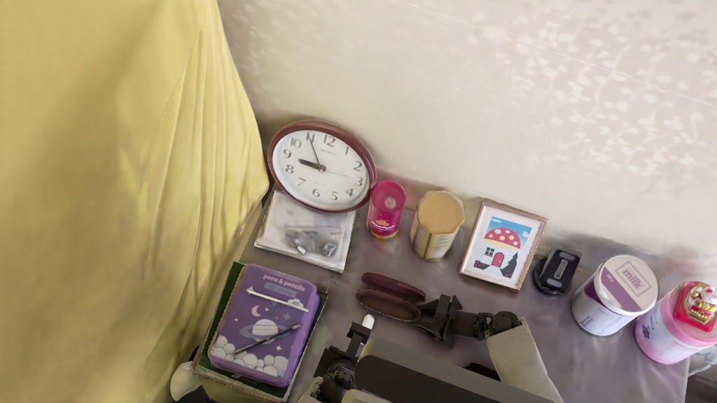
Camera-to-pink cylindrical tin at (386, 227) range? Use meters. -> 1.58 metres.
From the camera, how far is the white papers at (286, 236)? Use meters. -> 1.60 metres.
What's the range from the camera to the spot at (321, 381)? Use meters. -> 1.24 metres.
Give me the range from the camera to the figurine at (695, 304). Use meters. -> 1.36 metres.
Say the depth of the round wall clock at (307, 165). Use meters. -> 1.55 metres.
